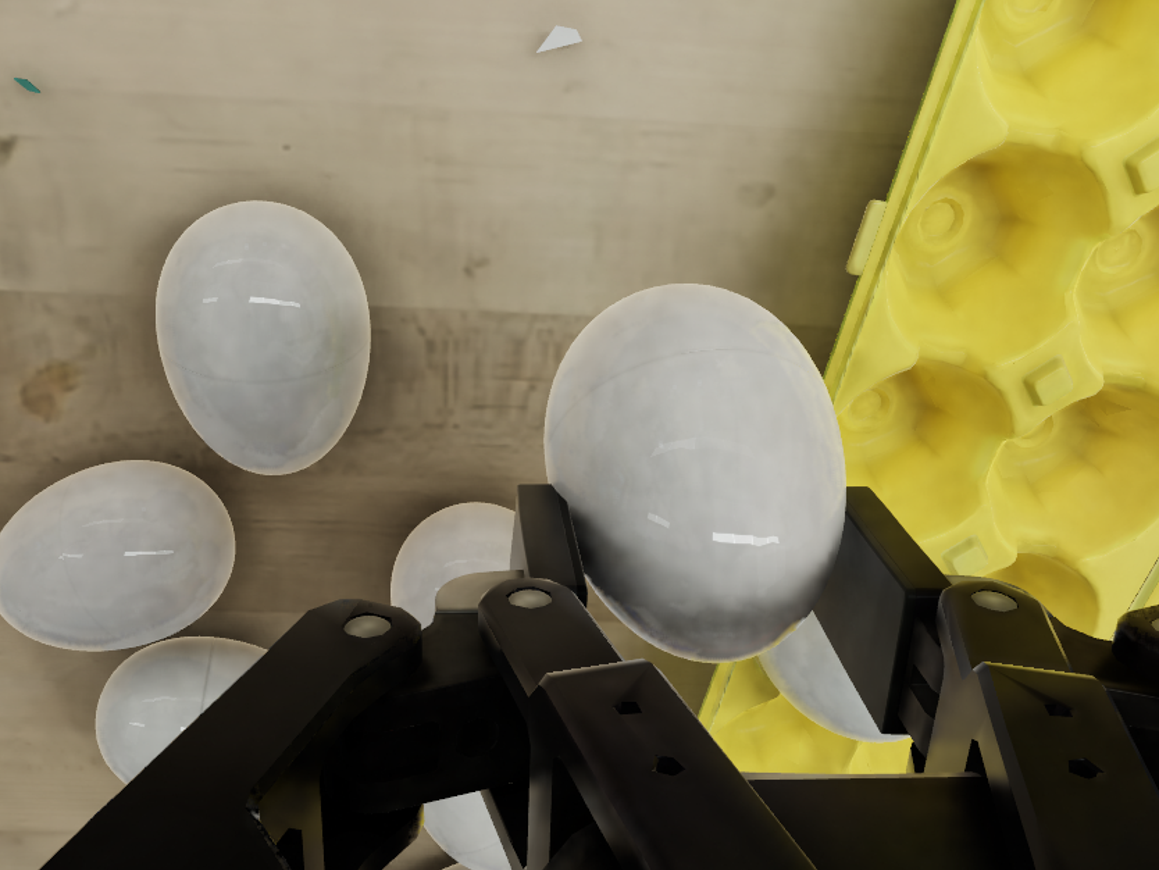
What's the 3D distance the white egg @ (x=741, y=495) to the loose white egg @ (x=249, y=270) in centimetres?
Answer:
11.6 centimetres.
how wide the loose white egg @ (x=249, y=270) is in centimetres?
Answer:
4.4 centimetres.
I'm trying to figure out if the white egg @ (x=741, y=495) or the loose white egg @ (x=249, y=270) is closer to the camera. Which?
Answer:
The white egg.
